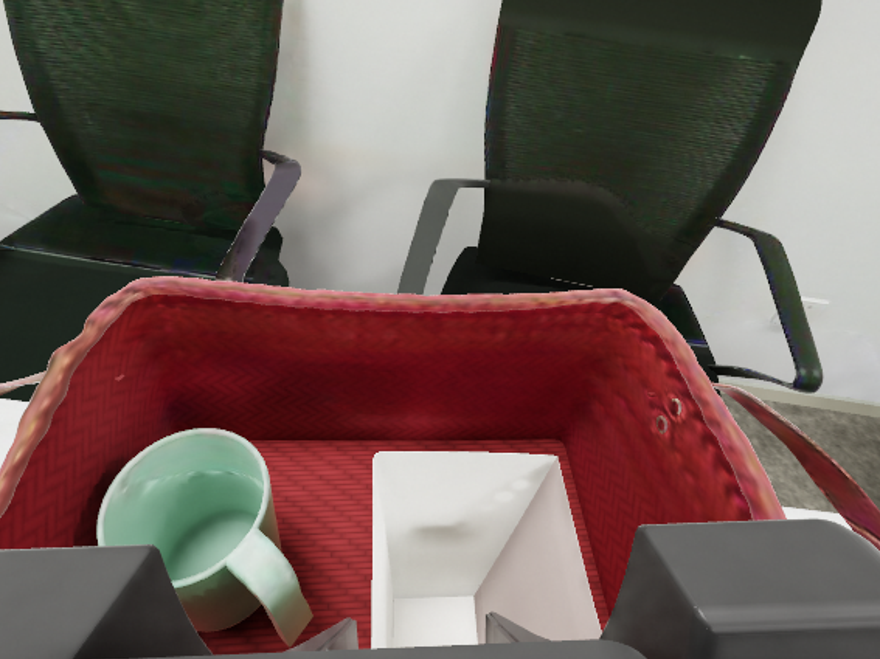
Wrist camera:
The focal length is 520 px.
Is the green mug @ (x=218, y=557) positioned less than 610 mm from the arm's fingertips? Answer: Yes.
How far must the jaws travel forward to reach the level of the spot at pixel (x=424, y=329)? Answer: 22.7 cm.
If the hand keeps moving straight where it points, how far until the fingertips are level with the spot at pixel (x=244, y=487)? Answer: 19.4 cm.
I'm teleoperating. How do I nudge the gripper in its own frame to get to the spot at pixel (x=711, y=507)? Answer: Right 16.5 cm, down 7.6 cm, forward 13.4 cm.
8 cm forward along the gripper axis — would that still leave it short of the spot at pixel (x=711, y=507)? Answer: Yes.
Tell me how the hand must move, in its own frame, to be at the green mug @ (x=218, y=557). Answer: Left 14.2 cm, down 15.7 cm, forward 18.9 cm.
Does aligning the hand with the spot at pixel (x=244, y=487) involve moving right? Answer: No.
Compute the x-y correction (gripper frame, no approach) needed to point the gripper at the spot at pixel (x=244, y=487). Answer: Left 11.9 cm, down 10.3 cm.
